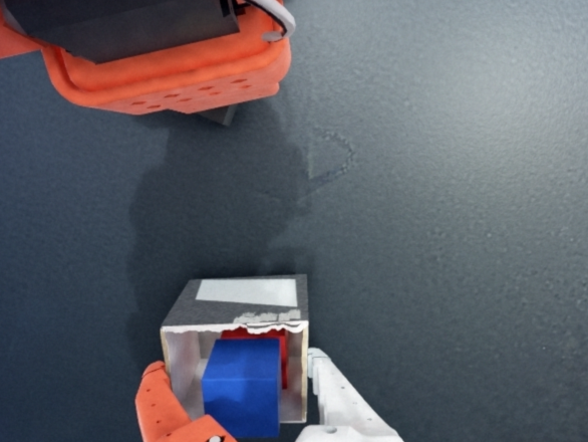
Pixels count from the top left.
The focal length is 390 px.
Could you estimate how far point (x=240, y=406) is from the camera?
6.2 inches.
Tell me the distance between the camera and point (x=517, y=232).
8.3 inches.
In the actual world, the blue cube @ (x=234, y=376) is how far from point (x=240, y=406)?
0.5 inches.
